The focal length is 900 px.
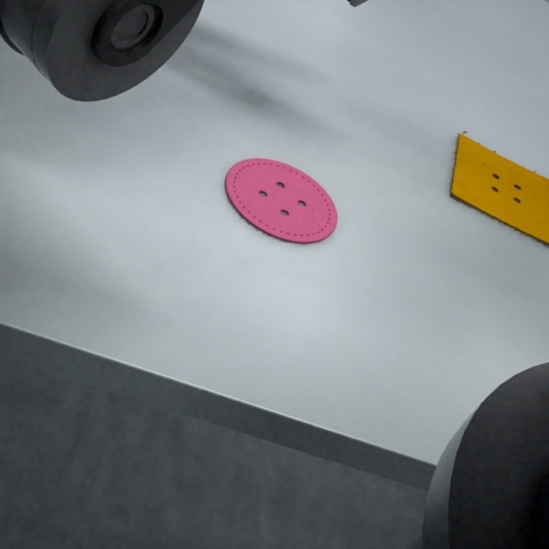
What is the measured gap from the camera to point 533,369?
28.5cm

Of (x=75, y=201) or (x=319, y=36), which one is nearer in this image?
(x=75, y=201)

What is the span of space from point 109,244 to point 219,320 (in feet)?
0.255

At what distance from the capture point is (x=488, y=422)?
0.260 m

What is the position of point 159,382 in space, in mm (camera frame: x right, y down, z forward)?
(-60, 56, 467)

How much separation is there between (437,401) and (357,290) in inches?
3.50

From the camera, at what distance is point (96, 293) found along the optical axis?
486 millimetres

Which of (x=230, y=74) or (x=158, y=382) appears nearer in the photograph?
(x=158, y=382)

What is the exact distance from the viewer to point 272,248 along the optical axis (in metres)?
0.569

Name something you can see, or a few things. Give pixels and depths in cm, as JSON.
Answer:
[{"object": "pink button", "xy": [253, 208], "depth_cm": 58.6}]

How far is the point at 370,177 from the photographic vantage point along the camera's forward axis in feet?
2.200

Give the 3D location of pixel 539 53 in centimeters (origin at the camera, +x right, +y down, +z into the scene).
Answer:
(28.6, -23.8, 97.0)

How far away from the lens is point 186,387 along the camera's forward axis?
0.468 m

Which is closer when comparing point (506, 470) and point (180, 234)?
point (506, 470)

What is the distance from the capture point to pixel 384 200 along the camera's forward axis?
2.153ft

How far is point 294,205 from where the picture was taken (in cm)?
60.5

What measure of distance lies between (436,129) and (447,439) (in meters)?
0.333

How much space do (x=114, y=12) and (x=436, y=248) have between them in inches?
14.70
